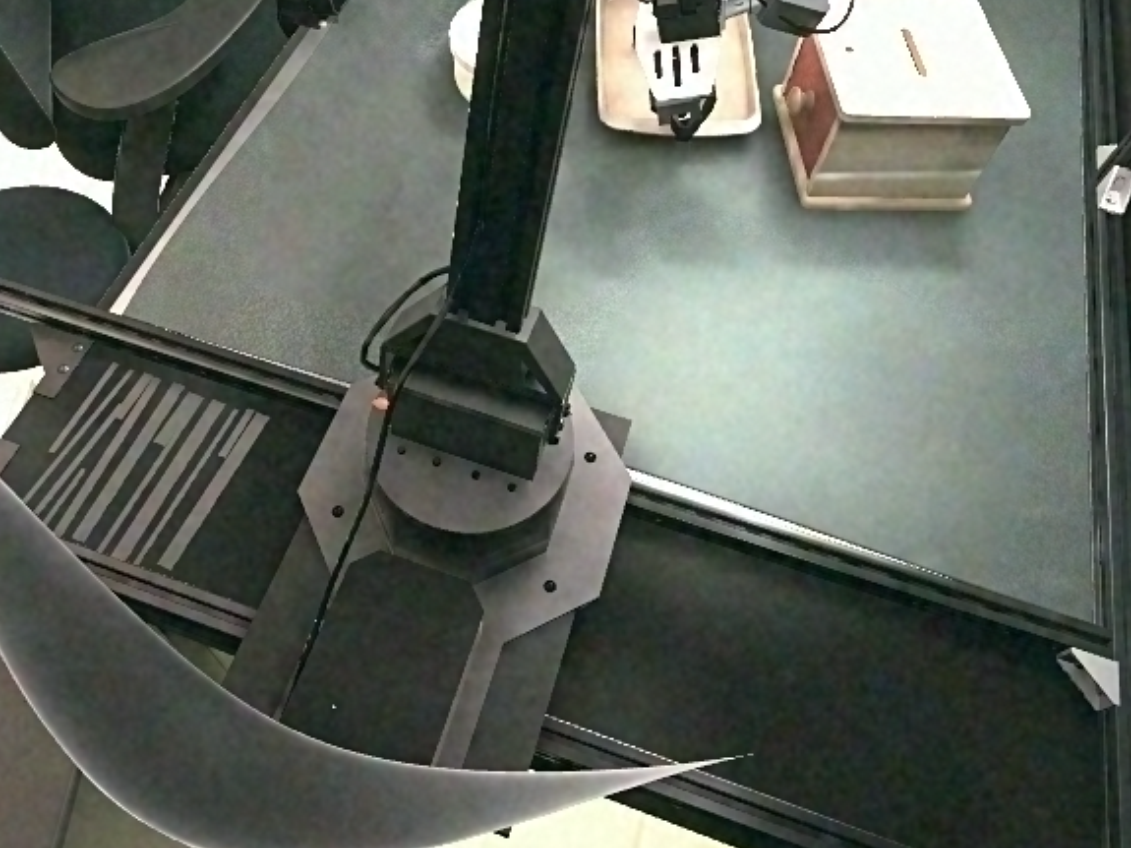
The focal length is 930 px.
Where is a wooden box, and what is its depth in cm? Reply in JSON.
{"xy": [919, 144], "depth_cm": 75.0}
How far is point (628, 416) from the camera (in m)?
0.687
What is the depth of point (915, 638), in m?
0.602
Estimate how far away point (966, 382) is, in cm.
71.2
